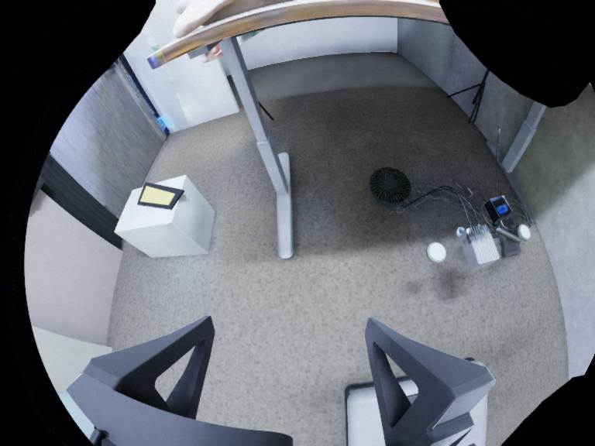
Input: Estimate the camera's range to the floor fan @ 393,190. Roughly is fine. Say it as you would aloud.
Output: ninety-seven centimetres
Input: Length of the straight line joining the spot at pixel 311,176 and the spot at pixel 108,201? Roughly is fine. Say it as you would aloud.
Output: one hundred thirty-eight centimetres
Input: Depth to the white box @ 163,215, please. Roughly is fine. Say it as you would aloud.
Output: eighty-two centimetres
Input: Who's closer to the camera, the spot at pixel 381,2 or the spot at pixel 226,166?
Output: the spot at pixel 381,2
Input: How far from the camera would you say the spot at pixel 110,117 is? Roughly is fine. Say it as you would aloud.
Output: one hundred eleven centimetres
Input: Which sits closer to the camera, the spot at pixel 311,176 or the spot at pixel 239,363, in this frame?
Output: the spot at pixel 239,363
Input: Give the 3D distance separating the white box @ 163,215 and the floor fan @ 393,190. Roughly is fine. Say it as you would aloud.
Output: one hundred three centimetres
